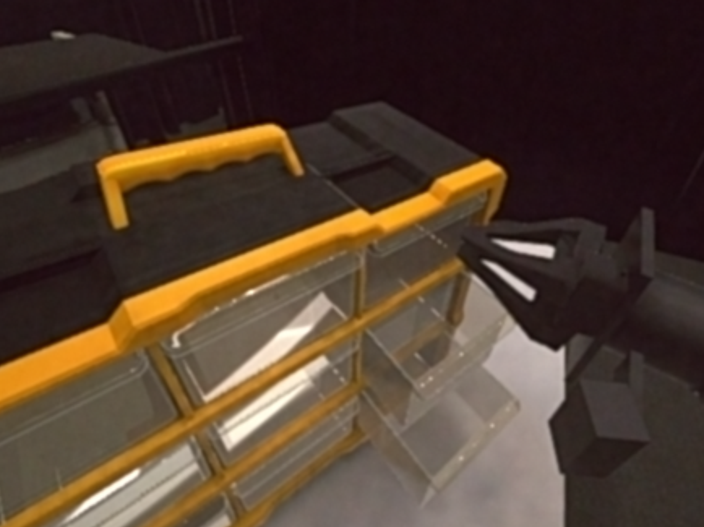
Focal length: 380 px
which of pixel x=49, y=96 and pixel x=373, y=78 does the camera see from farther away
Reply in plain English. It's pixel x=373, y=78.
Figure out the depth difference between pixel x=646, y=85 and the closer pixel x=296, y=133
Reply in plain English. About 88.5 cm.
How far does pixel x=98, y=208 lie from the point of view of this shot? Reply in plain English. Estimated at 25.1 cm.
